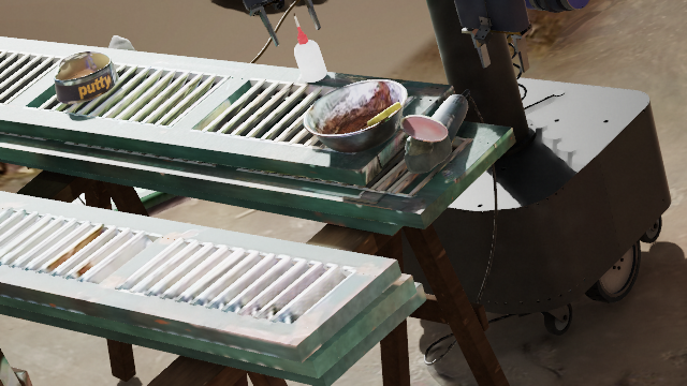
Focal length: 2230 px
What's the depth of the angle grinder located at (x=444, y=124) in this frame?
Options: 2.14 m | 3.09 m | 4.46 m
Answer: 4.46 m
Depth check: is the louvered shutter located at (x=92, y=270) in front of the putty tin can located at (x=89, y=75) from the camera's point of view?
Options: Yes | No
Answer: Yes
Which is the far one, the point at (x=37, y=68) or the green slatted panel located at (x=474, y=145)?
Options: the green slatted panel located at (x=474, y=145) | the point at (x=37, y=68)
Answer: the point at (x=37, y=68)
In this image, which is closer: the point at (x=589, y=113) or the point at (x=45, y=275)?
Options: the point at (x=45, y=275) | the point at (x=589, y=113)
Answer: the point at (x=45, y=275)
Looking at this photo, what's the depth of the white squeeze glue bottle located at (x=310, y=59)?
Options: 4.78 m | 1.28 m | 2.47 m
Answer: 4.78 m
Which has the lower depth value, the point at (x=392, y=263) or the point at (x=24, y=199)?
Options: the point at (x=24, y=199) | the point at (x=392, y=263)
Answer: the point at (x=392, y=263)
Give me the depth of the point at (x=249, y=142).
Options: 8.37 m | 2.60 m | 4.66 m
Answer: 4.66 m
